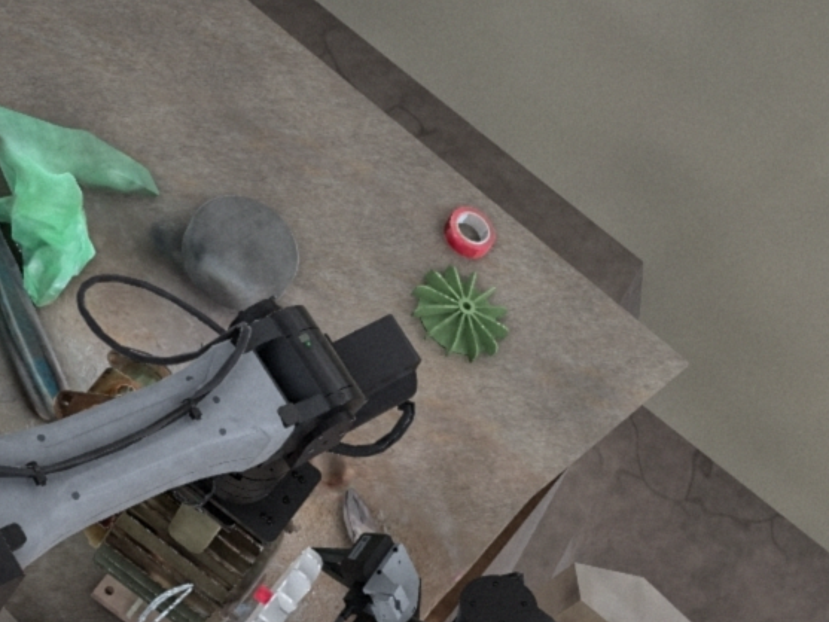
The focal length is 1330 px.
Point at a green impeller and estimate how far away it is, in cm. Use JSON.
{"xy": [442, 298], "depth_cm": 139.5}
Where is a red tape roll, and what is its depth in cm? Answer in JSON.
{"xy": [456, 244], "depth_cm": 144.8}
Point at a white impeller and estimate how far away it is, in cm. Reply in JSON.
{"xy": [289, 581], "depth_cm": 106.4}
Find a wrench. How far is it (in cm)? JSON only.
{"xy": [11, 295], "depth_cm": 119.9}
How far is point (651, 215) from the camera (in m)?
2.481
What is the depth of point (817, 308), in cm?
244.2
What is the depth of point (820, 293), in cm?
241.7
